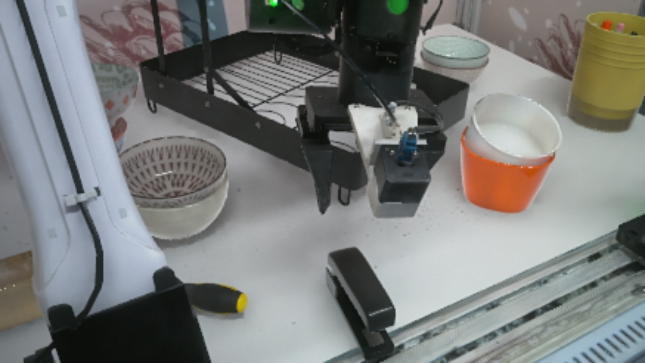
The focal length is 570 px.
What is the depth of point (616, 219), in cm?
69.7
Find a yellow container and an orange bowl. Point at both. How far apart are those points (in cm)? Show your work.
Yellow container: pixel (610, 74), depth ≈ 83.3 cm
Orange bowl: pixel (478, 180), depth ≈ 66.7 cm
Difference across the image ≈ 27.3 cm
Depth difference = 83.3 - 66.7 = 16.6 cm
Straight-line distance = √(difference across the image² + depth difference²) = √(27.3² + 16.6²) = 32.0 cm
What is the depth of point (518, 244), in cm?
64.4
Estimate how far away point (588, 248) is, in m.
0.646
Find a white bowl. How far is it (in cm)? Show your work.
Pixel: (533, 127)
Opposite edges: (471, 116), (559, 146)
Span in pixels = √((559 - 471)² + (146 - 116)²) = 93 px
Actual span ≈ 10.6 cm
Depth = focal length · actual span / span in pixels = 570 · 10.6 / 93 = 65.0 cm
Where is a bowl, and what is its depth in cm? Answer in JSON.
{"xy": [177, 166], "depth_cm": 64.0}
